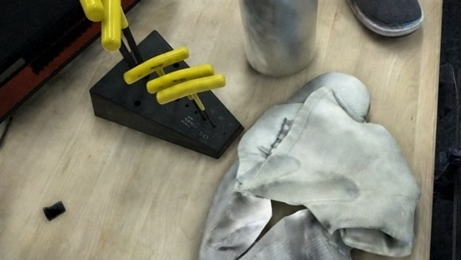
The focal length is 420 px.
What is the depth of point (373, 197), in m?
0.431
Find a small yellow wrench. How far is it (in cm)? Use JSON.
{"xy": [156, 61], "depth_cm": 46.7}
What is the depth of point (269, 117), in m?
0.530
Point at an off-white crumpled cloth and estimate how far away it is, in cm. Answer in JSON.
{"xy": [307, 150], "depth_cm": 49.5}
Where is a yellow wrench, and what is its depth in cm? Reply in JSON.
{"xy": [210, 83], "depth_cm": 45.5}
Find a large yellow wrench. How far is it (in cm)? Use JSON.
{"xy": [109, 21], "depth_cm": 42.3}
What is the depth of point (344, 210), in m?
0.429
